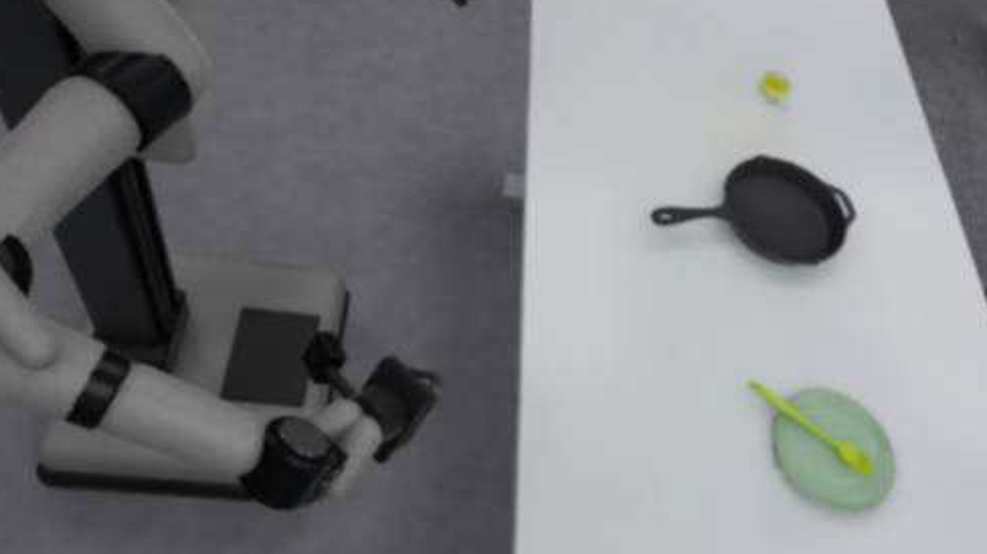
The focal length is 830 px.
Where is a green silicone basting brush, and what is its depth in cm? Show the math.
Location: (862, 468)
Endpoints: (760, 395), (871, 469)
Span in pixels = √((871 − 760)² + (469 − 395)²) = 133 px
Physical span ≈ 18.4 cm
Distance = focal length × physical span ÷ span in pixels = 830 × 18.4 ÷ 133 = 114.8 cm
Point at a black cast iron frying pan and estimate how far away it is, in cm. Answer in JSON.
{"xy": [767, 195], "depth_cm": 141.8}
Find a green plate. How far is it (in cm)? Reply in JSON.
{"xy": [834, 478], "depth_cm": 114.7}
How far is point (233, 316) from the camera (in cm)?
164.2
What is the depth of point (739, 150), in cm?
146.8
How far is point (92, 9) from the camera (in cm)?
70.7
